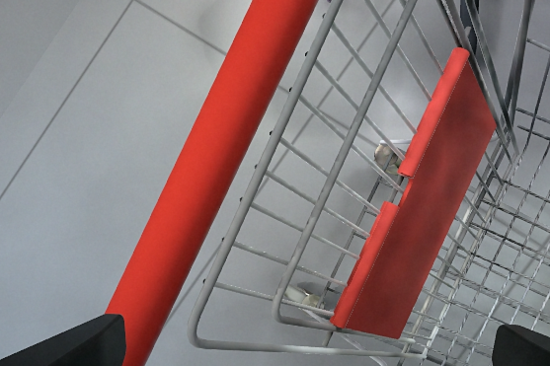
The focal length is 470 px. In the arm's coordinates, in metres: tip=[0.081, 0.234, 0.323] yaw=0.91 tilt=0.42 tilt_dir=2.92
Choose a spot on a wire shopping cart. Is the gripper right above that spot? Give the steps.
Wire shopping cart: at (457, 125)
Going straight down, the gripper lands at: (344, 289)
Error right in the picture ~ 0.103 m
Error up in the picture ~ 0.157 m
Picture right, in the arm's axes = (cos(yaw), sin(yaw)) = (cos(0.91), sin(0.91)) = (0.614, 0.790)
Picture up, in the arm's axes = (-sin(yaw), cos(yaw)) = (-0.790, 0.614)
Move = error right * picture right + error up * picture up = 0.103 * (0.614, 0.790) + 0.157 * (-0.790, 0.614) = (-0.061, 0.178) m
New position = tip + move = (0.081, 0.234) + (-0.061, 0.178) = (0.020, 0.412) m
Length of the move = sqrt((-0.061)**2 + 0.178**2) = 0.188 m
Lined up (within 0.02 m)? 0.188 >= 0.02, so no
